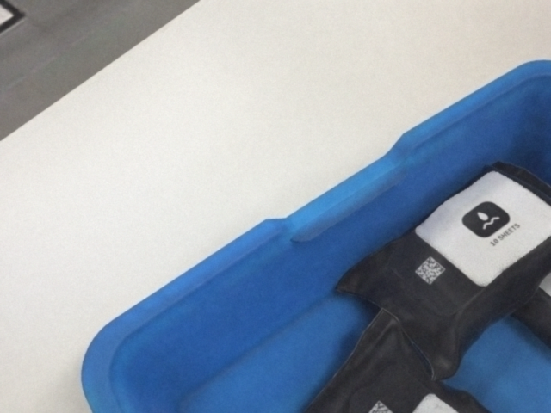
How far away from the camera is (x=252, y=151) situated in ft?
1.347

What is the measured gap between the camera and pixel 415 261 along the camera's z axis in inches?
12.74

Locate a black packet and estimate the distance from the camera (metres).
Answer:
(443,311), 0.304 metres

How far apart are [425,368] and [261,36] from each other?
296 millimetres

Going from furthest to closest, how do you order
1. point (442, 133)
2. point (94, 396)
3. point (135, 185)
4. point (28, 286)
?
point (135, 185), point (28, 286), point (442, 133), point (94, 396)

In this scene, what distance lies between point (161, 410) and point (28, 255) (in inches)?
5.94

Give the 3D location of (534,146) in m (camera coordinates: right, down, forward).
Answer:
(0.165, -0.038, 0.368)

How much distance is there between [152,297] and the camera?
0.882 feet

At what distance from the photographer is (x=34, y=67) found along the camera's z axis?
1528 millimetres

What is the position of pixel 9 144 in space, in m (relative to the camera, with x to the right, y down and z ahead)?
(-0.194, -0.045, 0.422)

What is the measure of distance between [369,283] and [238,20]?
0.263 metres

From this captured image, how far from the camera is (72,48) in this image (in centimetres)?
156.1

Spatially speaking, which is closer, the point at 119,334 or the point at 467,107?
the point at 119,334

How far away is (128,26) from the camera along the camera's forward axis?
5.249 ft

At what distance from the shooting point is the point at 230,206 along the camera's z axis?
387 mm

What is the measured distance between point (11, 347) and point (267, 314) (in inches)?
6.11

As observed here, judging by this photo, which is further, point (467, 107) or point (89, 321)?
point (89, 321)

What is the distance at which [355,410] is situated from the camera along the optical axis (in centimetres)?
29.6
